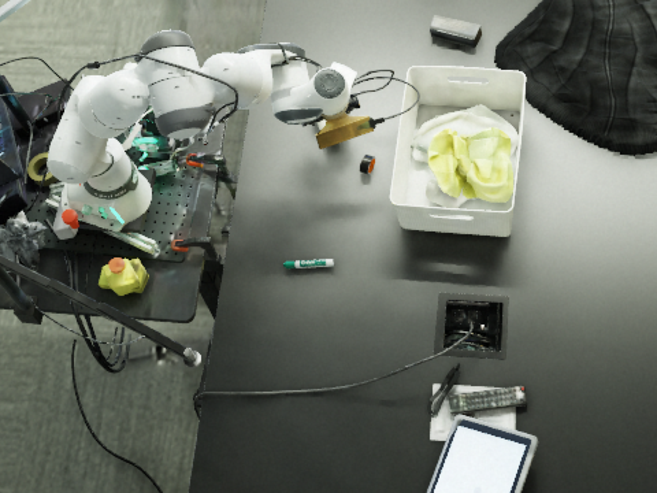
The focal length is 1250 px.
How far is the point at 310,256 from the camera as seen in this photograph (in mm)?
3047

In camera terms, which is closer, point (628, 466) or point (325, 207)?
point (628, 466)

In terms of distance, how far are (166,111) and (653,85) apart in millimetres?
1276

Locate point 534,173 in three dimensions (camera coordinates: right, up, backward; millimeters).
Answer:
(505, 180, -3069)

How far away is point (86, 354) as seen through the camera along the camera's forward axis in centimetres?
381.0

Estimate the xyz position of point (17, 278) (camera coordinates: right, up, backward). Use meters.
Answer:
(-0.749, -0.077, -3.012)

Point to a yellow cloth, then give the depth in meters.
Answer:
(455,166), 2.999 meters

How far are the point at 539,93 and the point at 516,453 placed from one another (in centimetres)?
93.3

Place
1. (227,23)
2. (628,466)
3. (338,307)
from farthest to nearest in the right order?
1. (227,23)
2. (338,307)
3. (628,466)

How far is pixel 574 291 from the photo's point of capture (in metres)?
2.930

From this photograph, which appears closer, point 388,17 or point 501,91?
point 501,91

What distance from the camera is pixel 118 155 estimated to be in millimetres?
2833

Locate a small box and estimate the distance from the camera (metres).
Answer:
(459, 34), 3.207 metres

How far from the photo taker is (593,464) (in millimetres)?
2757

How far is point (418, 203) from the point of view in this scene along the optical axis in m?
3.067

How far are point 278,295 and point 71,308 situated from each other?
19.65 inches

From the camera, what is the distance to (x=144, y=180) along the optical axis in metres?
3.036

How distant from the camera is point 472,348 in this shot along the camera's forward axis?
9.607 ft

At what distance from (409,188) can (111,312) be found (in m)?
0.873

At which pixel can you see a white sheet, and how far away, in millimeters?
(440, 433), 2825 millimeters
